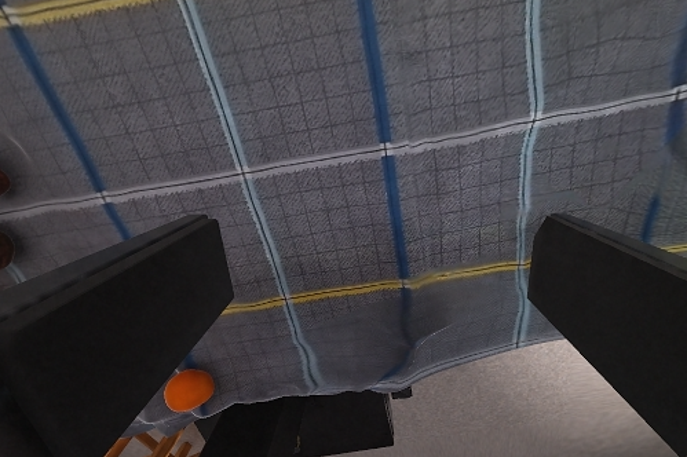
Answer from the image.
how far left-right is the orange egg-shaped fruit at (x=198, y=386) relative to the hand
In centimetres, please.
15.7 cm left
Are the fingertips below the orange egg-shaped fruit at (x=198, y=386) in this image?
No
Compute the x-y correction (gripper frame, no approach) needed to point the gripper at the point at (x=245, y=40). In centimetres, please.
8.0 cm left / 8.6 cm up
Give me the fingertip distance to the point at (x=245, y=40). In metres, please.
Approximately 0.185 m
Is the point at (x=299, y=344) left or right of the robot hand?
Left
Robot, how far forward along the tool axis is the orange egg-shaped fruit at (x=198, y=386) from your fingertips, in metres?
Approximately 0.116 m
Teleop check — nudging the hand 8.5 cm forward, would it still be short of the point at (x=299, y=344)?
Yes
